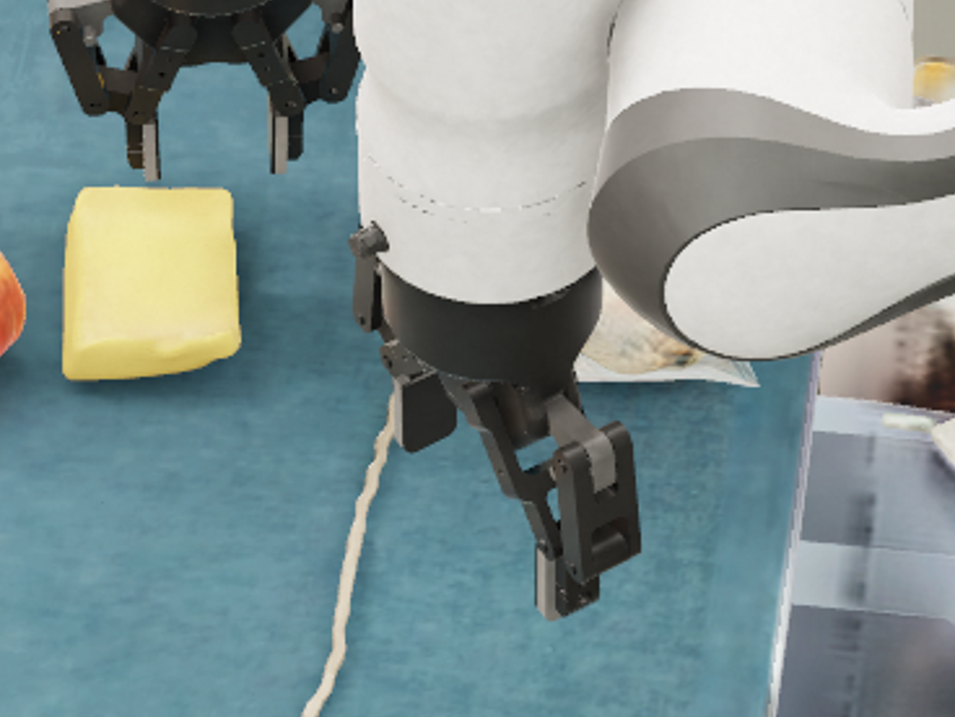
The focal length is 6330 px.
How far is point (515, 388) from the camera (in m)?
2.14
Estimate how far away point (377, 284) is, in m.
2.21
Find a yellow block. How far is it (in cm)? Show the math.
Location: (159, 294)
Opposite edges: (65, 283), (236, 283)
Apparent size = 236 - 65 = 171 px
Actual size ≈ 7.5 cm
Distance from the camera = focal length × actual size / apparent size = 6330 × 7.5 / 171 = 277.6 cm
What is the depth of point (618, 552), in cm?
215.6
